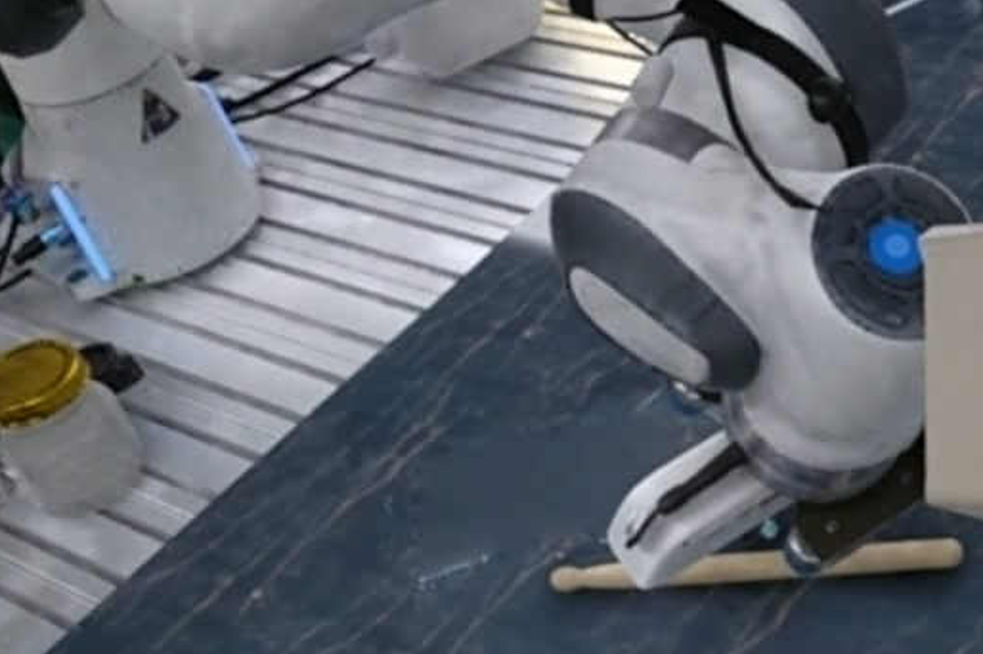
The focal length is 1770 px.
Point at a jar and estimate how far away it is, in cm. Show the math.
Position in the image: (96, 446)
Opposite edges: (24, 479), (131, 427)
Size in pixels = √((131 − 24)² + (479 − 427)²) = 119 px
Real size ≈ 7.3 cm
Depth = focal length × real size / size in pixels = 1770 × 7.3 / 119 = 108.6 cm
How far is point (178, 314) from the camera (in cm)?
127.6
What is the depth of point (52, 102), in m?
1.213
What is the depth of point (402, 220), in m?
1.315
